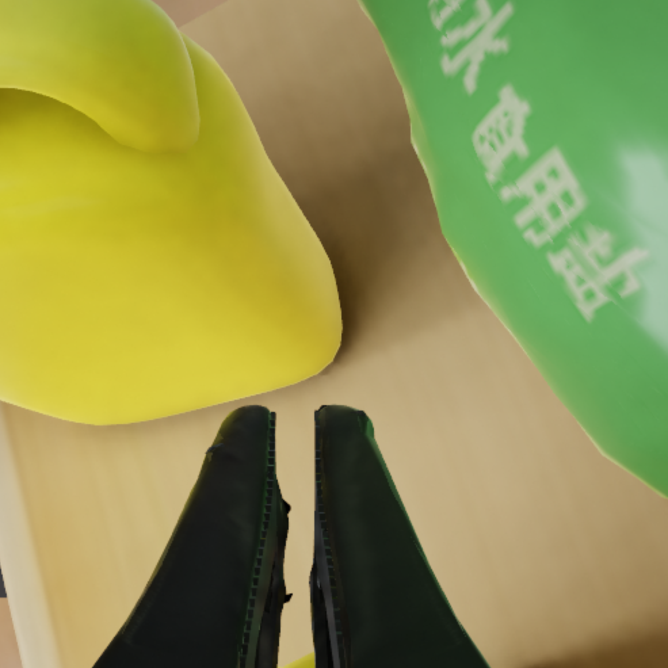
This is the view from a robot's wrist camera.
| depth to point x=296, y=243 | 32.2 centimetres |
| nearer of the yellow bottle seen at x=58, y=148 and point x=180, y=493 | the yellow bottle seen at x=58, y=148 |
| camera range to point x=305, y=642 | 36.5 centimetres |
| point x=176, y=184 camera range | 23.5 centimetres |
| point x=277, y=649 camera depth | 10.1 centimetres |
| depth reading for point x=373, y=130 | 41.0 centimetres |
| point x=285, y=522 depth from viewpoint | 10.8 centimetres |
